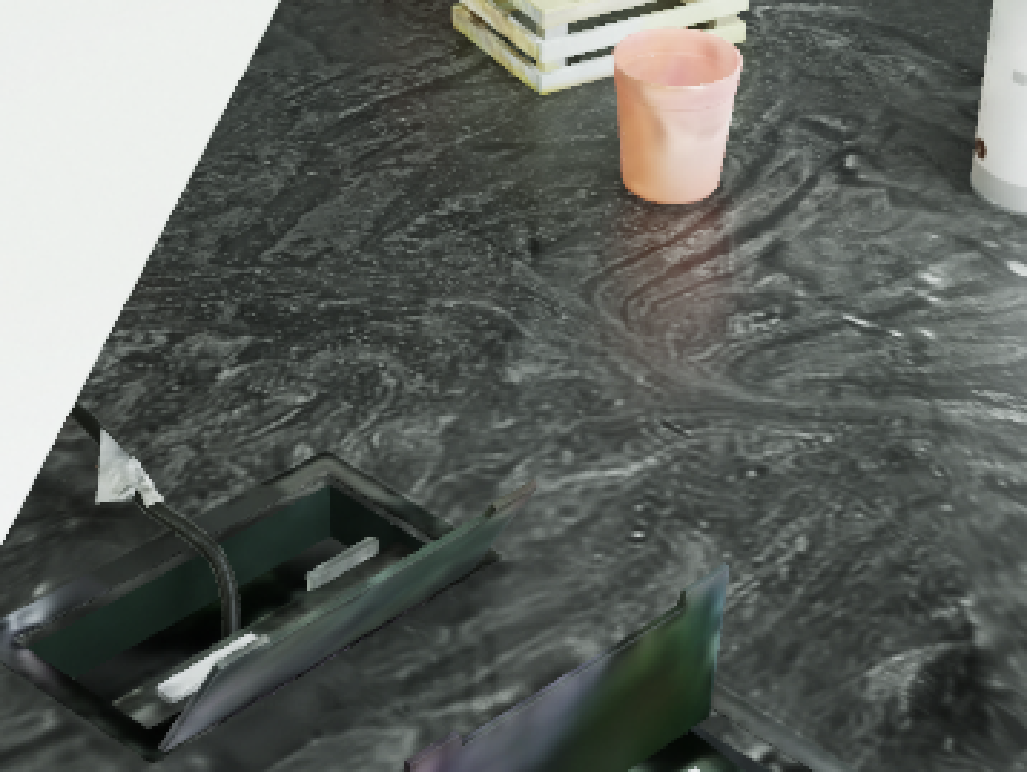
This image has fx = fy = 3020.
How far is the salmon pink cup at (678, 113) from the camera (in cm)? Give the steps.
Physical size ~ 10.5 cm
Endpoints: (678, 28), (678, 203)
Apparent size = 203 - 28 = 175 px
Depth = focal length * physical size / apparent size = 3020 * 10.5 / 175 = 181.2 cm
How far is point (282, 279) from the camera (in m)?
1.690
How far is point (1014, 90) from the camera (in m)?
1.754
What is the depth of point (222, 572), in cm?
145.8
